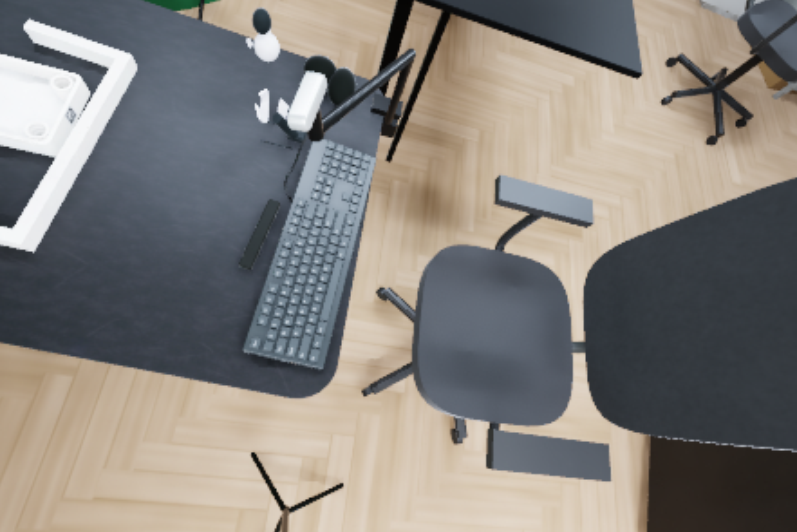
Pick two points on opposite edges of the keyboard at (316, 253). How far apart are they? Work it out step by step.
Real size ≈ 13.0 cm
Edge pixels: (278, 244), (350, 262)
Apparent size = √((350 − 278)² + (262 − 244)²) = 74 px
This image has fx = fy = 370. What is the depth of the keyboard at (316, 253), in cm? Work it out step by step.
Depth = focal length × real size ÷ apparent size = 370 × 13.0 ÷ 74 = 65.0 cm
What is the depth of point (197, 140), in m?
0.693
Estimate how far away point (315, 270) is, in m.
0.655
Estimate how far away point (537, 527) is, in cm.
135.9
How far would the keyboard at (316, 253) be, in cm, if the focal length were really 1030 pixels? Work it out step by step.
Depth = focal length × real size ÷ apparent size = 1030 × 13.0 ÷ 74 = 180.9 cm
